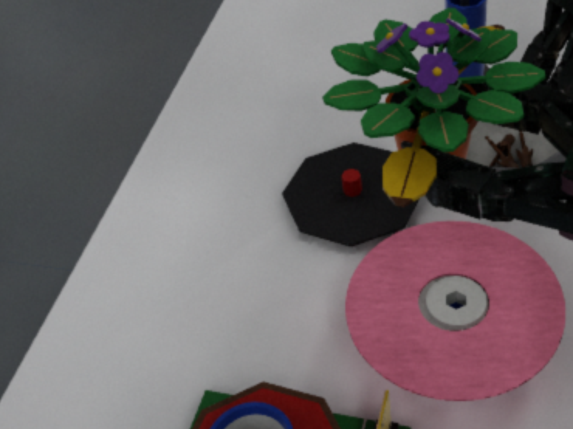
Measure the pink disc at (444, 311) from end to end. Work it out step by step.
True size ≈ 19.4 cm
Edge pixels: (345, 311), (564, 311)
Apparent size = 564 − 345 = 219 px
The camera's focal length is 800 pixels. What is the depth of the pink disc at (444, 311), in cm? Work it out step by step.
Depth = focal length × true size / apparent size = 800 × 19.4 / 219 = 70.9 cm
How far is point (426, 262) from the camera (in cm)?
75.5
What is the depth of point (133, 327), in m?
0.812
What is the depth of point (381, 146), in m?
0.973
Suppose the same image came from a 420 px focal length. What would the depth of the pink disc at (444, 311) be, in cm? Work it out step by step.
Depth = focal length × true size / apparent size = 420 × 19.4 / 219 = 37.2 cm
